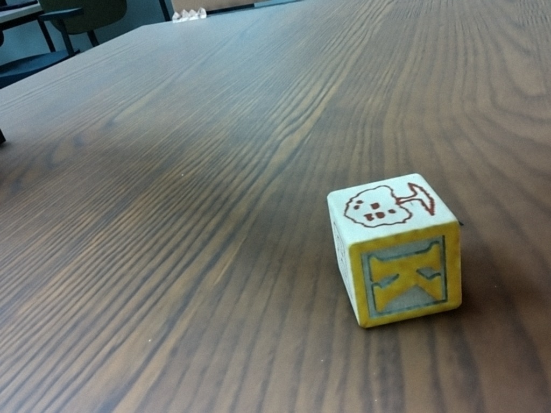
How far is the block near column 401, row 264 from me, looking through this camera?
14 centimeters.

How far is the spot at pixel column 261, row 364 from me, looking through this camera?
14 centimeters.

How far is the spot at pixel column 465, row 69 from me, looking through this camera?
33 centimeters.

How far is the spot at pixel column 341, row 264 from me, looking through this camera?
16 centimeters.

How far is the spot at pixel column 437, row 255 from me, looking through this camera?
14 centimeters.

How far is the spot at pixel column 549, row 211 from me, looking through this camera?
18 centimeters.

